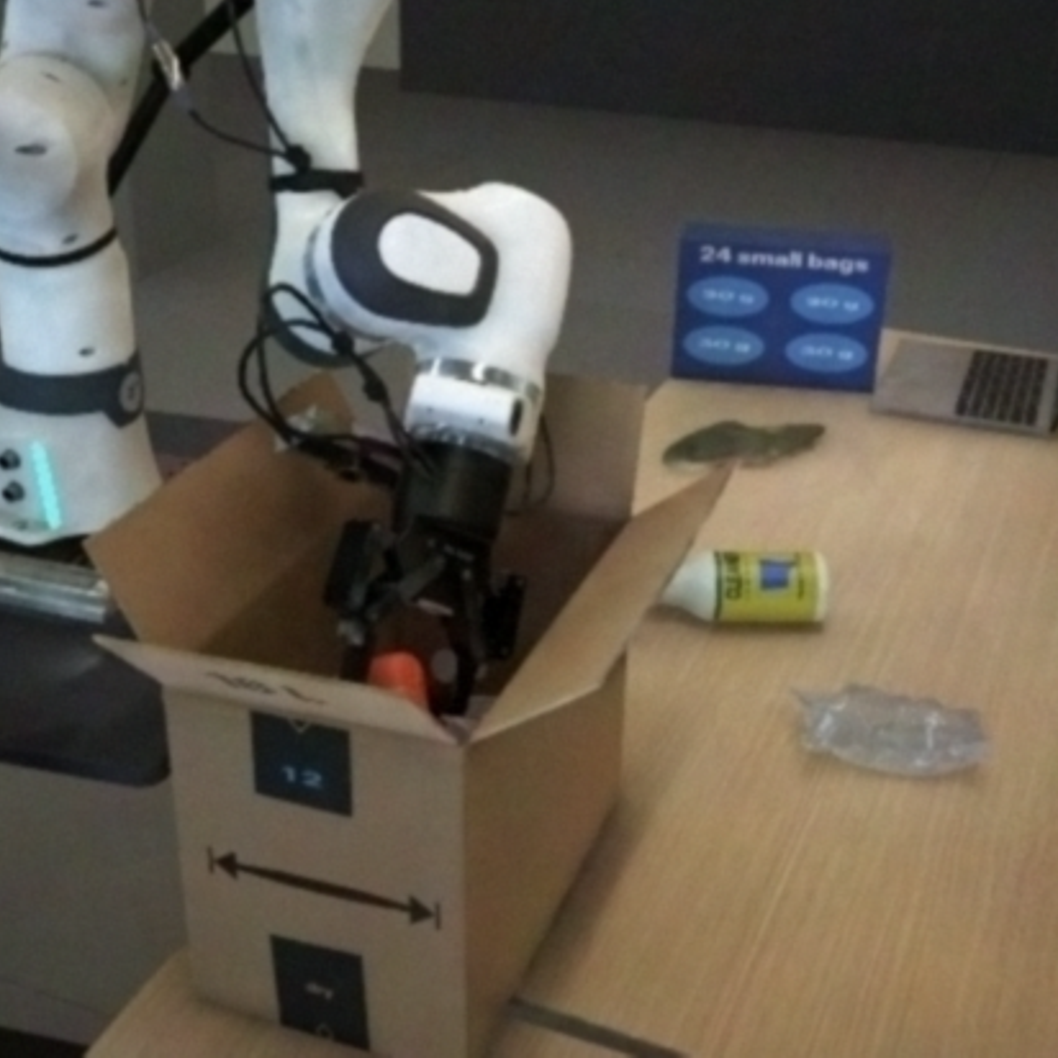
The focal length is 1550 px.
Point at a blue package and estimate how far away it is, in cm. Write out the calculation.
Pixel: (761, 322)
Endpoints: (675, 300), (882, 314)
Size in pixels = sqrt((882 - 675)**2 + (314 - 300)**2) = 207 px
True size ~ 27.5 cm
Depth = focal length * true size / size in pixels = 1550 * 27.5 / 207 = 205.9 cm
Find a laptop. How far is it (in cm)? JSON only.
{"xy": [987, 383], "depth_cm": 211.9}
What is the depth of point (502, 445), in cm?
100.1
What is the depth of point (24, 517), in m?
1.33
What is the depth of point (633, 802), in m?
1.30
